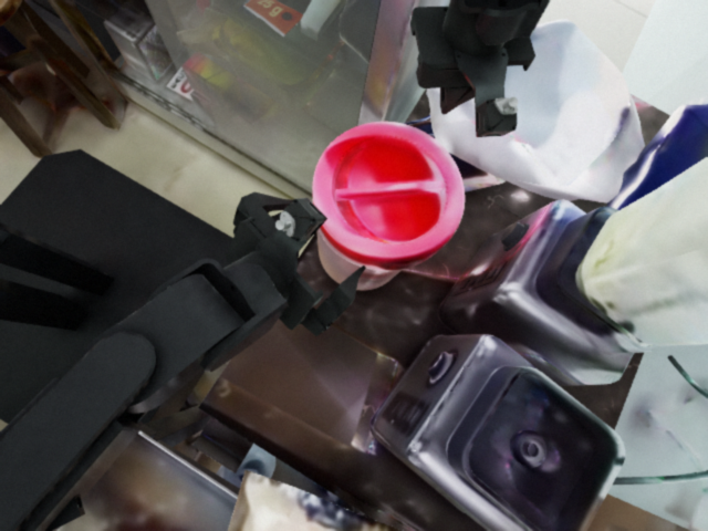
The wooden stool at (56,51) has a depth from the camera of 1.222 metres.
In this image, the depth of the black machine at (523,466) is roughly 0.406 metres.
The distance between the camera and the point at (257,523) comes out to 0.320 metres.
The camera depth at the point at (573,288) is 0.457 metres.
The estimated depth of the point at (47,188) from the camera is 1.027 metres.
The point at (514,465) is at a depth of 0.405 metres.
